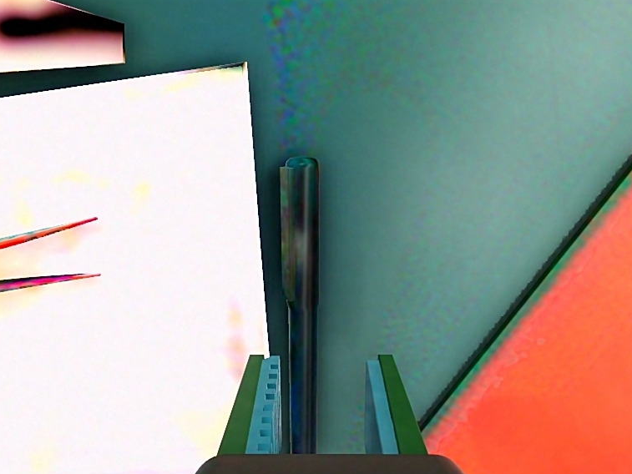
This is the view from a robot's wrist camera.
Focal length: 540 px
- Give me the range from the camera to the tweezers near (4, 287). (Unit: cm) Roughly is fine.
- 14 cm
- distance camera the black pen near (302, 281)
(Unit: cm) Roughly is fine.
- 14 cm
- how far away is pixel (32, 441) from the camera in this shot
(Unit: cm) Roughly is fine.
- 16 cm
- Say the depth of pixel (50, 328). (Unit: cm) Roughly is fine.
- 15 cm
